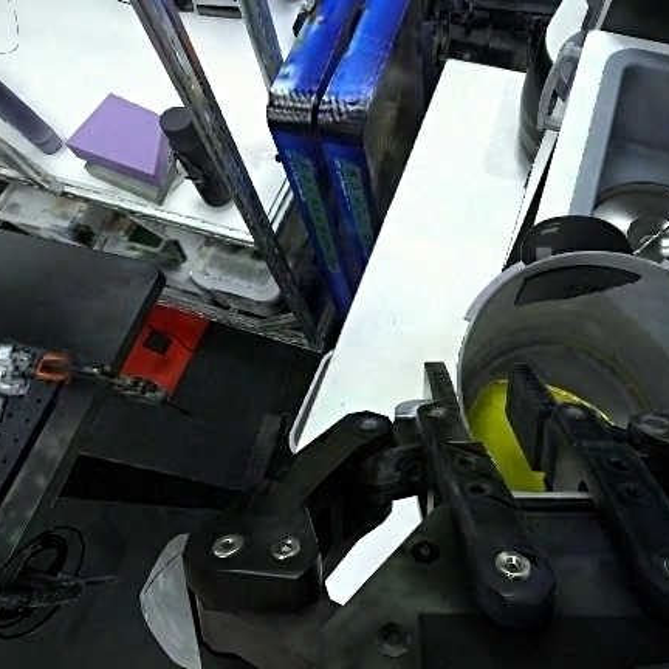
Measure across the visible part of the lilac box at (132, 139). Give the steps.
Real span: about 22.3 cm
Edges: (83, 121), (170, 153)
Apparent span = sqrt((170 - 83)^2 + (153 - 121)^2) = 93 px
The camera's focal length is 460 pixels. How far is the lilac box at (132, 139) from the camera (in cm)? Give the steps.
Distance from the camera = focal length * real span / apparent span = 460 * 22.3 / 93 = 110.3 cm
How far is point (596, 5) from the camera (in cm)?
44.6
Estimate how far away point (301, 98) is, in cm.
88.4
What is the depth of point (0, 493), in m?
0.530
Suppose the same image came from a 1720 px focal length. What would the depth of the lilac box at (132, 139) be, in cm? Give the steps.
Distance from the camera = focal length * real span / apparent span = 1720 * 22.3 / 93 = 412.4 cm
